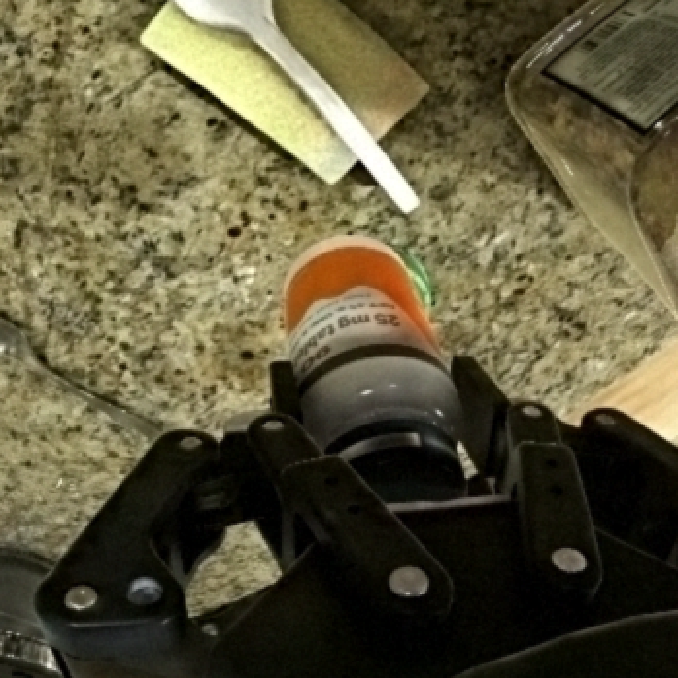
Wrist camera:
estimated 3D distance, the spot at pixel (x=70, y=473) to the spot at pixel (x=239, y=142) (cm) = 30.3
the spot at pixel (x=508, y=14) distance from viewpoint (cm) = 23.6
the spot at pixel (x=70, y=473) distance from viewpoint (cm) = 40.9
